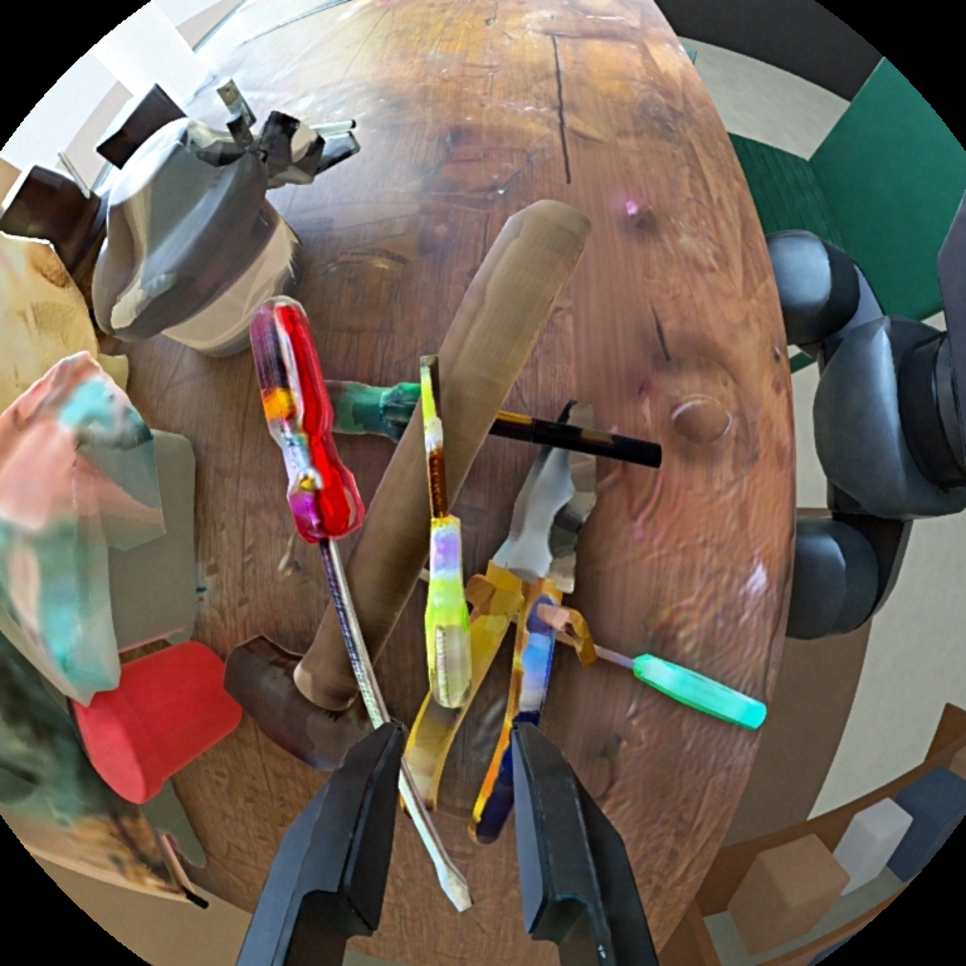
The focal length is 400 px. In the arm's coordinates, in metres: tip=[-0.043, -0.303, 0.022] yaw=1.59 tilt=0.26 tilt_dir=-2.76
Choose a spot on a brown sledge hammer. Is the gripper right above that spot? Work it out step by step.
Brown sledge hammer: pixel (530, 287)
Spot straight below the gripper: (482, 654)
Offset right in the image ~ 0.018 m
Offset up in the image ~ 0.122 m
Image right, in the arm's axes = (cos(yaw), sin(yaw)) = (cos(1.59), sin(1.59)) = (-0.019, 1.000)
Image up, in the arm's axes = (-sin(yaw), cos(yaw)) = (-1.000, -0.019)
Move = offset right * image right + offset up * image up = 0.018 * (-0.019, 1.000) + 0.122 * (-1.000, -0.019) = (-0.122, 0.016) m
Goal = tip + move = (-0.043, -0.303) + (-0.122, 0.016) = (-0.165, -0.287) m
Distance to move = sqrt((-0.122)**2 + 0.016**2) = 0.123 m
Lined up (within 0.02 m)? 0.123 >= 0.02, so no
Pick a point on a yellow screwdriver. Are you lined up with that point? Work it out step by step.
Yellow screwdriver: pixel (449, 610)
Spot straight below the gripper: (482, 654)
Offset right in the image ~ -0.008 m
Offset up in the image ~ 0.023 m
Image right, in the arm's axes = (cos(yaw), sin(yaw)) = (cos(1.59), sin(1.59)) = (-0.019, 1.000)
Image up, in the arm's axes = (-sin(yaw), cos(yaw)) = (-1.000, -0.019)
Move = offset right * image right + offset up * image up = -0.008 * (-0.019, 1.000) + 0.023 * (-1.000, -0.019) = (-0.023, -0.008) m
Goal = tip + move = (-0.043, -0.303) + (-0.023, -0.008) = (-0.066, -0.311) m
Distance to move = sqrt((-0.023)**2 + (-0.008)**2) = 0.024 m
Lined up (within 0.02 m)? 0.024 >= 0.02, so no
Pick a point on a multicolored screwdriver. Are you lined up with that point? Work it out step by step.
Multicolored screwdriver: pixel (278, 342)
Spot straight below the gripper: (482, 654)
Offset right in the image ~ -0.073 m
Offset up in the image ~ 0.116 m
Image right, in the arm's axes = (cos(yaw), sin(yaw)) = (cos(1.59), sin(1.59)) = (-0.019, 1.000)
Image up, in the arm's axes = (-sin(yaw), cos(yaw)) = (-1.000, -0.019)
Move = offset right * image right + offset up * image up = -0.073 * (-0.019, 1.000) + 0.116 * (-1.000, -0.019) = (-0.115, -0.075) m
Goal = tip + move = (-0.043, -0.303) + (-0.115, -0.075) = (-0.158, -0.378) m
Distance to move = sqrt((-0.115)**2 + (-0.075)**2) = 0.137 m
Lined up (within 0.02 m)? 0.137 >= 0.02, so no
